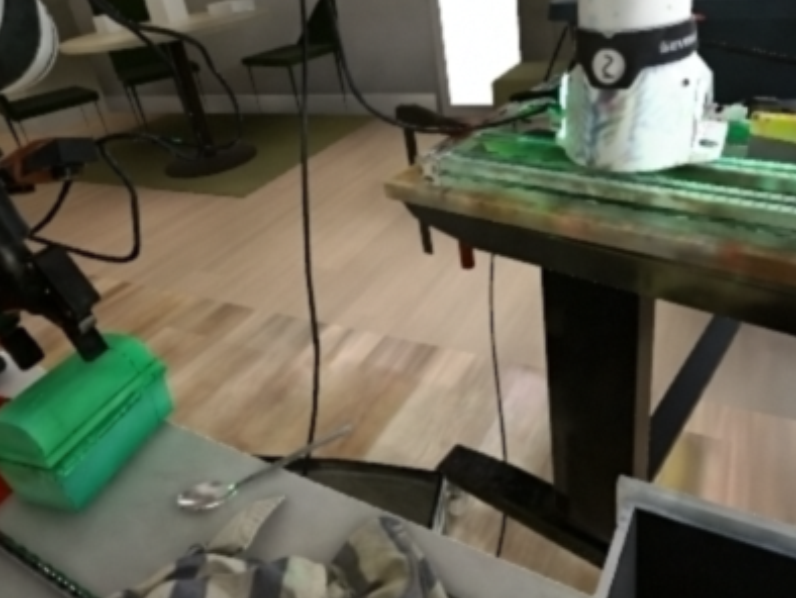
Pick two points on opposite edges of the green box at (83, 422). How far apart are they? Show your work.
Real size ≈ 10.9 cm
Edge pixels: (39, 378), (123, 462)
Size in the image = √((123 - 39)² + (462 - 378)²) = 119 px
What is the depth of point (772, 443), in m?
1.230
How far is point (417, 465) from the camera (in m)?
1.301
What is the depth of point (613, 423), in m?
0.797
